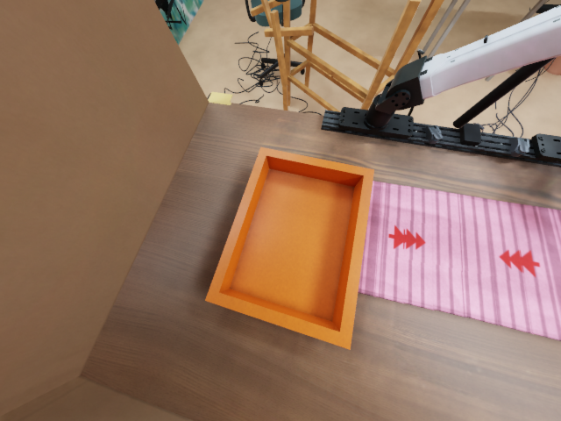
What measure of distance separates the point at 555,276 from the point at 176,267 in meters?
0.86

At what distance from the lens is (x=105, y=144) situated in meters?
0.34

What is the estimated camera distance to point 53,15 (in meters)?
0.25

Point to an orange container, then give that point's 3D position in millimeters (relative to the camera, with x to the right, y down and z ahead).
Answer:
(300, 203), at (52, -20, 465)

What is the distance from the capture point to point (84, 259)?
0.34 m

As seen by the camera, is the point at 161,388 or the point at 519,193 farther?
the point at 519,193

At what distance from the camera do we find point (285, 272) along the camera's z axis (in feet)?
1.36

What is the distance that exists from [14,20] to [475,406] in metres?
0.94

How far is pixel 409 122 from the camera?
1.603ft

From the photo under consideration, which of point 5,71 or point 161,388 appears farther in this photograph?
point 161,388

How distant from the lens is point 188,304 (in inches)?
16.08

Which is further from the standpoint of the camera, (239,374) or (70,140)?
(239,374)

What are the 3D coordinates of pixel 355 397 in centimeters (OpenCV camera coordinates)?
(14.6, 36.5, 34.0)

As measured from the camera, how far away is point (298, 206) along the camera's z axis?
1.515 feet

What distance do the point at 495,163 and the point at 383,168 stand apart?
0.29m

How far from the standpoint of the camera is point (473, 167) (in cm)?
47.2

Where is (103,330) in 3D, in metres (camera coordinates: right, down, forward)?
(-0.407, 0.276, 0.402)

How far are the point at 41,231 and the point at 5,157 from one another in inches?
4.58
